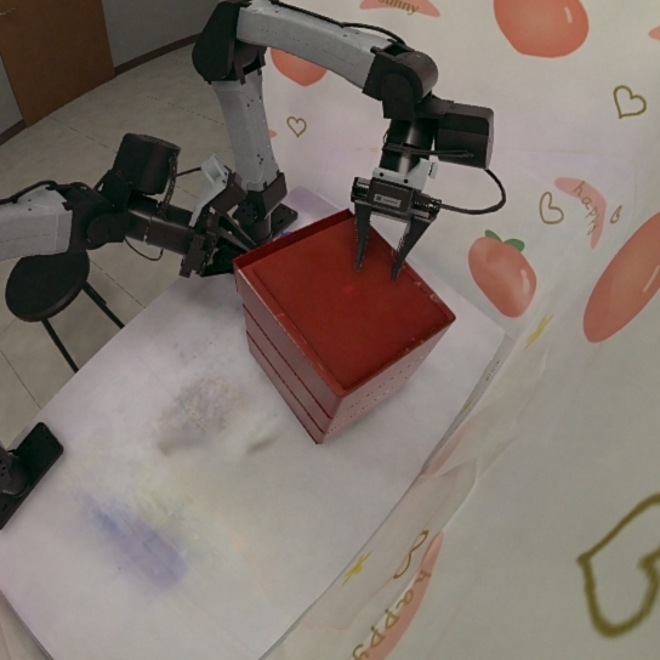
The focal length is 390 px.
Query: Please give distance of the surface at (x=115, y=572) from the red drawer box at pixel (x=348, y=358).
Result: 45.7 centimetres.
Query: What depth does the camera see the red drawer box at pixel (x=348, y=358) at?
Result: 40.1 centimetres.
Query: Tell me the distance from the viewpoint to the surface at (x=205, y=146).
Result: 206.0 centimetres.
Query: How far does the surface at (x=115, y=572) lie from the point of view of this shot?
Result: 42.9 centimetres.
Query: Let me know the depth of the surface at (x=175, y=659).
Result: 37.7 centimetres.
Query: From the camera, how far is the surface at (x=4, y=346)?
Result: 130.7 centimetres.
